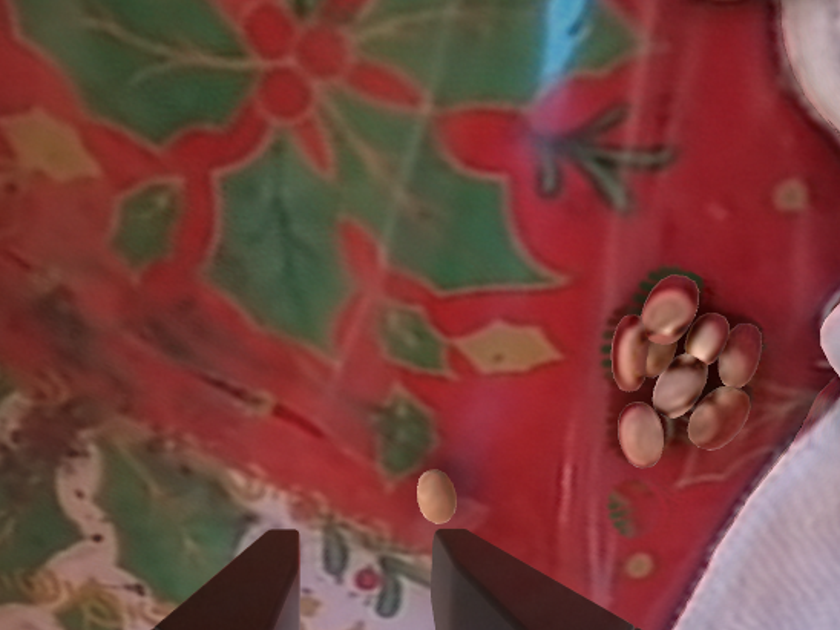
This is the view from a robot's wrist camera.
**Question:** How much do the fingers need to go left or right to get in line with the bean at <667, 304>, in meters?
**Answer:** Right 0.047m.

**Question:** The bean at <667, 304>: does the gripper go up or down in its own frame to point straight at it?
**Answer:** Up.

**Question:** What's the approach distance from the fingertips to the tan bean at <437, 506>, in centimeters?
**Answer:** About 3.1cm.

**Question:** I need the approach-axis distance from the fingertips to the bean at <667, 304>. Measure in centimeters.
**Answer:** About 2.8cm.

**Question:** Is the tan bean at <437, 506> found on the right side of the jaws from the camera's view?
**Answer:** Yes.

